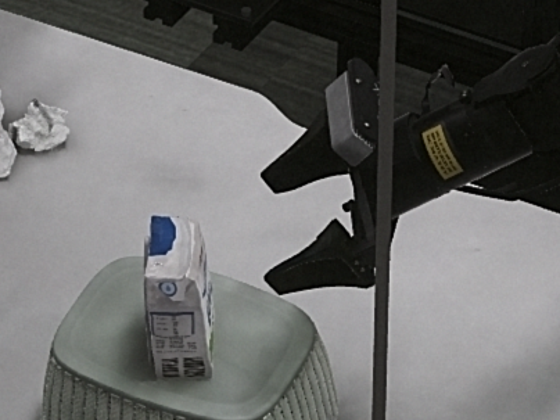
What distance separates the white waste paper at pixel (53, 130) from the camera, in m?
2.89
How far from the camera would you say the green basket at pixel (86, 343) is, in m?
2.54
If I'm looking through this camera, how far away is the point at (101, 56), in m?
2.99
